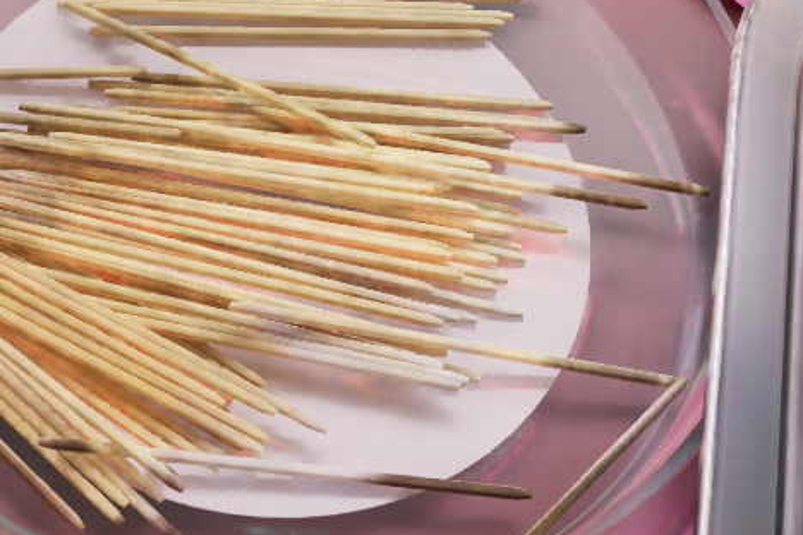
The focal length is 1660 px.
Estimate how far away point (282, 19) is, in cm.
26.6
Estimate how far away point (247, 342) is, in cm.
23.6
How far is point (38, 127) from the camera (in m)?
0.250
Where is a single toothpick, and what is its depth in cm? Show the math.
Position in the image: (465, 175)
Edges: (182, 127), (648, 206)
Size in the image = sqrt((648 - 182)^2 + (206 - 127)^2) = 473 px
True size ≈ 7.1 cm
Distance = focal length * true size / size in the image = 1660 * 7.1 / 473 = 24.9 cm
